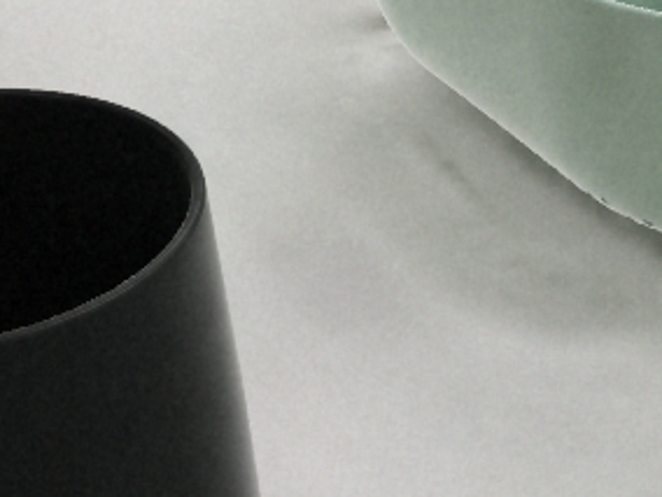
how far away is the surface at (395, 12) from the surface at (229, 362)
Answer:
The distance is about 26.6 cm.
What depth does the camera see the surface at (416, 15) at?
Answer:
57.9 cm.
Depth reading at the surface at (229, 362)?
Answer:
It's 35.5 cm away.
